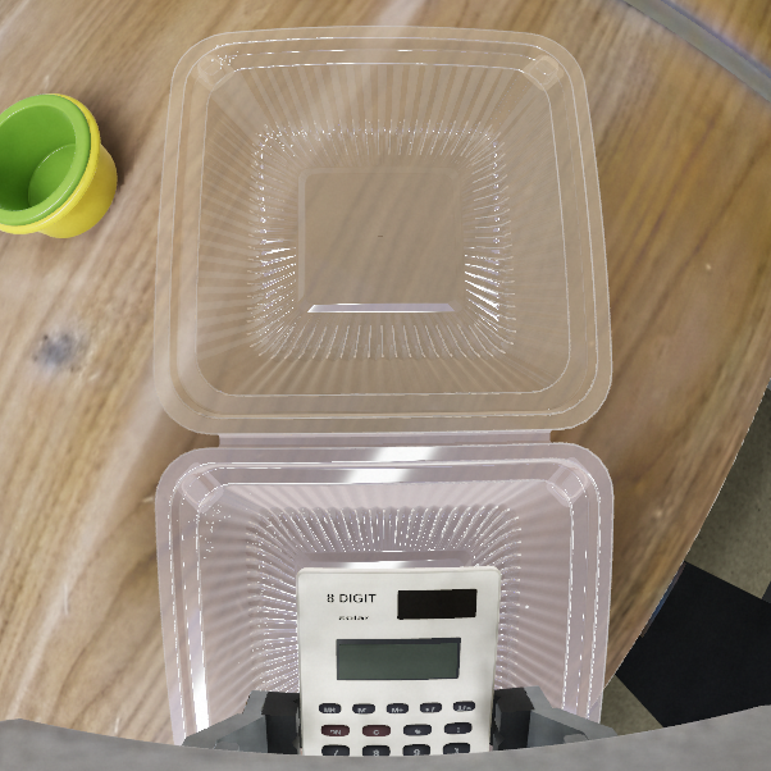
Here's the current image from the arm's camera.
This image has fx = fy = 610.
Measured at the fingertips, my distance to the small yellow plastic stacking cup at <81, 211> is 20.2cm.
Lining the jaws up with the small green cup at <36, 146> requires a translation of 14.1cm to the left and 19.3cm up.
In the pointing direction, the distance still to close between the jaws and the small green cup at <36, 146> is 4.4cm.
